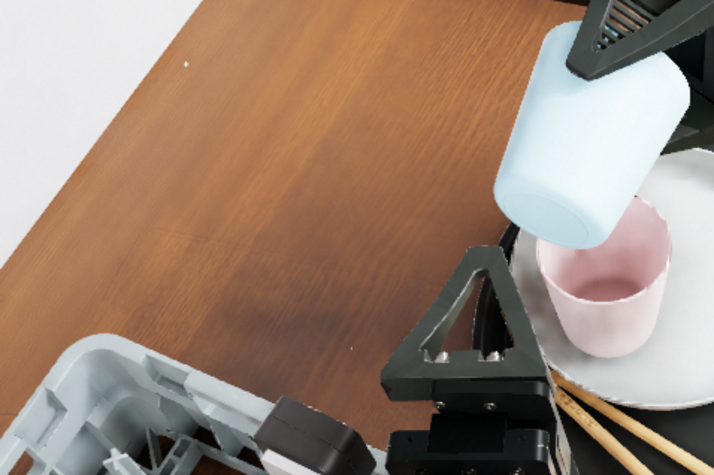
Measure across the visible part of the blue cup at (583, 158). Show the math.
Real size ≈ 8.6 cm
Edges: (551, 243), (617, 70)
Apparent size = √((617 − 551)² + (243 − 70)²) = 185 px
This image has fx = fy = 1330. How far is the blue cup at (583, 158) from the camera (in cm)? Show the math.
Depth = focal length × real size ÷ apparent size = 1330 × 8.6 ÷ 185 = 61.8 cm
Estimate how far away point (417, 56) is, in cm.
93.4
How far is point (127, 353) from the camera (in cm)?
71.7
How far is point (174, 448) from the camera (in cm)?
78.0
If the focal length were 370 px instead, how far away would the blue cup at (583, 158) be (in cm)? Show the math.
Depth = focal length × real size ÷ apparent size = 370 × 8.6 ÷ 185 = 17.2 cm
